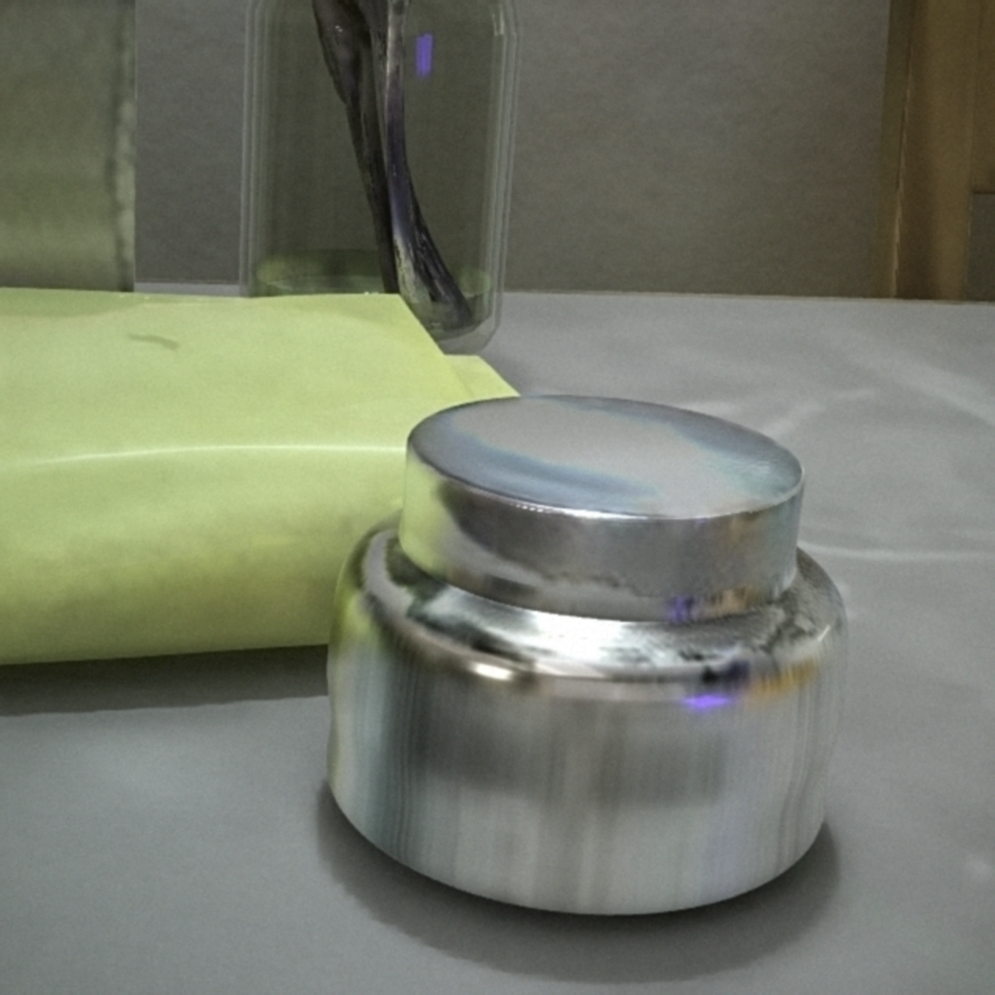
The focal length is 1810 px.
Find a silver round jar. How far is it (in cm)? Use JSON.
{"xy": [468, 714], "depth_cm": 25.3}
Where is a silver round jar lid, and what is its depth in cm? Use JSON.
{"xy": [527, 499], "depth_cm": 25.3}
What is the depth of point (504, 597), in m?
0.257
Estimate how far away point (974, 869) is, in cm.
28.4
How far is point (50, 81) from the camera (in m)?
0.467
